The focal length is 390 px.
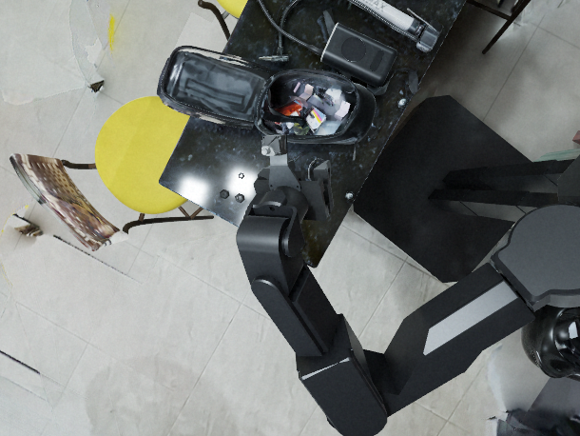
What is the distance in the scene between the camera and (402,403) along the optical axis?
0.594 meters

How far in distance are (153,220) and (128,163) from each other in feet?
0.867

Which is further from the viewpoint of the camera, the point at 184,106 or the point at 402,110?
the point at 402,110

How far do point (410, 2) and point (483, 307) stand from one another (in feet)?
2.063

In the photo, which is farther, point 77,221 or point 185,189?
point 77,221

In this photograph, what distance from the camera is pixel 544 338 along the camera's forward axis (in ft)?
3.525

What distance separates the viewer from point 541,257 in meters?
0.506

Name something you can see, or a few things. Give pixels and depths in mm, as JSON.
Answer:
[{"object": "black tool bag", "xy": [190, 77], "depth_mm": 736}, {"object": "black electric pump", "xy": [366, 66], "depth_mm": 782}, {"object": "yellow chair", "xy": [153, 136], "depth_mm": 1158}, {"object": "white hand pump", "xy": [385, 9], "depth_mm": 774}]

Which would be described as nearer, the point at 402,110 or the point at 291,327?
the point at 291,327

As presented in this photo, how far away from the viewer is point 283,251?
480mm

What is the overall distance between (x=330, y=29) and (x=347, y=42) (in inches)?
2.60

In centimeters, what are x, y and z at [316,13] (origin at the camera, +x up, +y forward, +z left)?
(42.7, 82.2, -5.5)

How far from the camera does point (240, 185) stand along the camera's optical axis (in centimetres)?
85.8

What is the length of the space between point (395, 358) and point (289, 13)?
70.4 centimetres

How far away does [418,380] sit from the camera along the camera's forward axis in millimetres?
575

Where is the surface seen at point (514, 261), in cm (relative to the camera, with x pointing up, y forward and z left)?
(-5.8, 52.1, -29.9)

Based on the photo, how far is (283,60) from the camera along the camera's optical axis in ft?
2.665

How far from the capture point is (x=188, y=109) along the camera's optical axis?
0.724 meters
